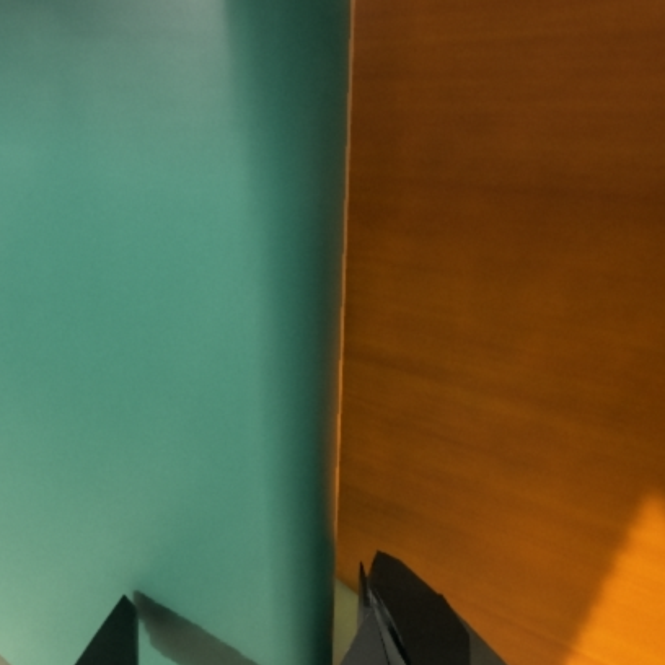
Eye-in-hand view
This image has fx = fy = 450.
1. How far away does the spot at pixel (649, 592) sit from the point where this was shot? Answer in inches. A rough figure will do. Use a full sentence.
The distance from the camera to the spot at pixel (649, 592) is 10 in.
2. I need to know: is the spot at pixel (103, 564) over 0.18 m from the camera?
No.
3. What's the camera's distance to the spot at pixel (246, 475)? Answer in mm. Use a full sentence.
From where the picture was taken, the spot at pixel (246, 475) is about 63 mm away.
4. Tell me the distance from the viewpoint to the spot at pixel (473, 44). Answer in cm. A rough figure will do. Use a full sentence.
Relative to the camera, the spot at pixel (473, 44) sits at a depth of 15 cm.
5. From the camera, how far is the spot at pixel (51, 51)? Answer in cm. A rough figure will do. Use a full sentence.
The z-distance from the camera to the spot at pixel (51, 51) is 4 cm.
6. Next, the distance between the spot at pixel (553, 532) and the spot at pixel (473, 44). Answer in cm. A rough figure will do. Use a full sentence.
The real-world distance between the spot at pixel (553, 532) and the spot at pixel (473, 44) is approximately 22 cm.
